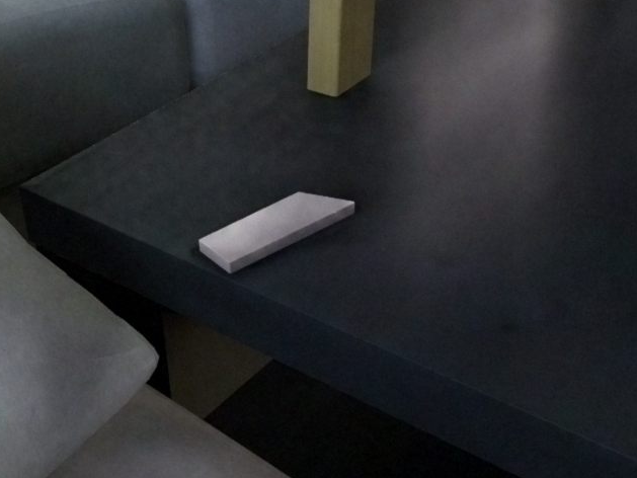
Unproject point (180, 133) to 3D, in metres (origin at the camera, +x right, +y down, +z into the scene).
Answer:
(-0.085, -0.065, 0.638)

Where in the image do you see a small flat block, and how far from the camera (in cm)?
(279,220), 54.0 cm

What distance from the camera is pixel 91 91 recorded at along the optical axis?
0.84m

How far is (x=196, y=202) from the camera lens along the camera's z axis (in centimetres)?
57.0

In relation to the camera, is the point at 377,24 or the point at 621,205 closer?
the point at 621,205

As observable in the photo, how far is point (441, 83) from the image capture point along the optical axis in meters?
0.69

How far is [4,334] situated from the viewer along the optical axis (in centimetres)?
43.5

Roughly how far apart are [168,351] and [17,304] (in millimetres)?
640

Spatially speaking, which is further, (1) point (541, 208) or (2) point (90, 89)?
(2) point (90, 89)

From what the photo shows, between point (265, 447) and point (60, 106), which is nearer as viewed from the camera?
point (265, 447)

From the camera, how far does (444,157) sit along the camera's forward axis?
0.61 meters

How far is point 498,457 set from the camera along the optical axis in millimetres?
455

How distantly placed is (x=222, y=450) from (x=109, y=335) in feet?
0.25

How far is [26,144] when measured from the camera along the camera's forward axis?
806 mm

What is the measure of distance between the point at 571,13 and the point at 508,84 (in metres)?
0.14

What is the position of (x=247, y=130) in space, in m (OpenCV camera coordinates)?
(-0.044, -0.067, 0.640)

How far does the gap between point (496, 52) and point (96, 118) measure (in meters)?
0.33

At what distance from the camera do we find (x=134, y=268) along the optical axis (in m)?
0.55
